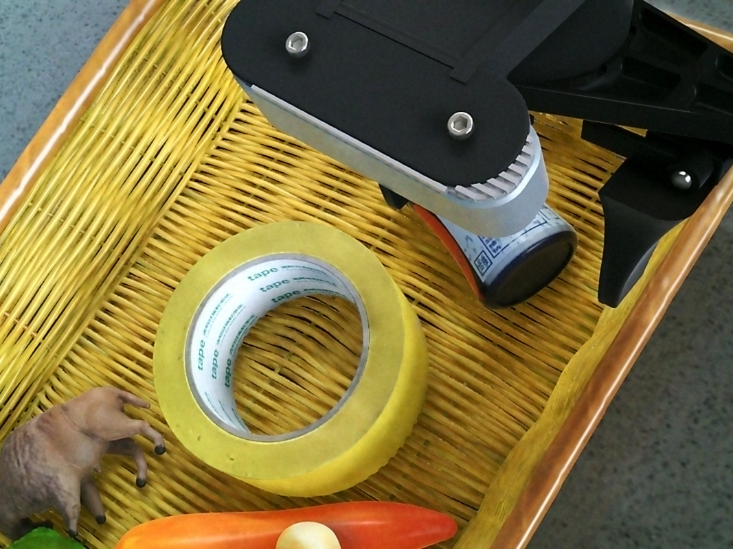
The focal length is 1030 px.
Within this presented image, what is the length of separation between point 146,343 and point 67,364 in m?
0.04

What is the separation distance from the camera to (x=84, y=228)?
0.49 metres

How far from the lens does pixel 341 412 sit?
1.311ft

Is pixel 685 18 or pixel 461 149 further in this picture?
pixel 685 18

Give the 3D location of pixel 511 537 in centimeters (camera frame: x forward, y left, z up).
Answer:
(34.3, -4.8, -8.8)

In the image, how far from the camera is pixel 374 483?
1.425 feet

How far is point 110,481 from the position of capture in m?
0.47

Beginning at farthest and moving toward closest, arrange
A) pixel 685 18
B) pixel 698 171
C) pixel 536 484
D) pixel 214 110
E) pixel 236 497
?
pixel 214 110 → pixel 685 18 → pixel 236 497 → pixel 536 484 → pixel 698 171

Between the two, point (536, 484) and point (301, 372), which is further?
point (301, 372)

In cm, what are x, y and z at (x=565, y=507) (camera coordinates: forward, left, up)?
(41.5, -8.0, -9.4)

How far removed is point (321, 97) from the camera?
8.59 inches

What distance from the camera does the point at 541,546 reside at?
412 mm

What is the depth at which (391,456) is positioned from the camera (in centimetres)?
43.3

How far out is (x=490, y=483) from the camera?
1.368 feet

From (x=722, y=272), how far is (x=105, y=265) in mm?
283

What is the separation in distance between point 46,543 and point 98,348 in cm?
9.6

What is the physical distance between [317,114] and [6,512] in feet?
1.02
